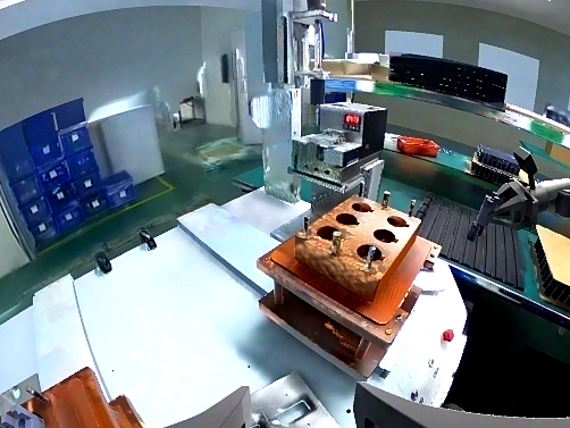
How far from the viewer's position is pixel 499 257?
0.513m

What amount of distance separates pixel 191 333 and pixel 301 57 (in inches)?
21.73

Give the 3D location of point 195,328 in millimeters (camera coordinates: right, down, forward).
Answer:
(-154, 196, 385)

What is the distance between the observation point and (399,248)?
27.0cm

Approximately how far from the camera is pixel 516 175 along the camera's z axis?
3.002 feet

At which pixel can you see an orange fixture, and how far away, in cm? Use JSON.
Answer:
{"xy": [341, 290], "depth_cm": 27.2}

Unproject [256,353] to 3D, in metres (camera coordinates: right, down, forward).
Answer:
(-0.045, 0.217, 0.349)

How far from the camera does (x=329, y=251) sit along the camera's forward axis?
0.270m

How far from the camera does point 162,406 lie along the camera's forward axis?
0.257m

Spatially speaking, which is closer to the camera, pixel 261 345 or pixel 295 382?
pixel 295 382

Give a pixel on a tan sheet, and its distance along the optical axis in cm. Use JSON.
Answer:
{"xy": [563, 252], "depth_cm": 40.3}

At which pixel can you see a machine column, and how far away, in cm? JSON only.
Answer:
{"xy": [300, 27], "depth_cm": 41.0}

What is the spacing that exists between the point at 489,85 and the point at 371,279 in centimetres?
65.6

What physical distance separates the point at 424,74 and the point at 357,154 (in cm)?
39.6

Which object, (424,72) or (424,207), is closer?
(424,72)

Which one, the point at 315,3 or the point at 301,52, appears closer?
the point at 315,3

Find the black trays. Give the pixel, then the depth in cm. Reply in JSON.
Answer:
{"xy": [491, 83], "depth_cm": 45.2}

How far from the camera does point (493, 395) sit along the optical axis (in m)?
0.694

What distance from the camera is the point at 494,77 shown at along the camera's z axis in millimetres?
440

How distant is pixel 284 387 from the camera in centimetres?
28.5

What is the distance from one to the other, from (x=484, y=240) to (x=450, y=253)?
0.175m
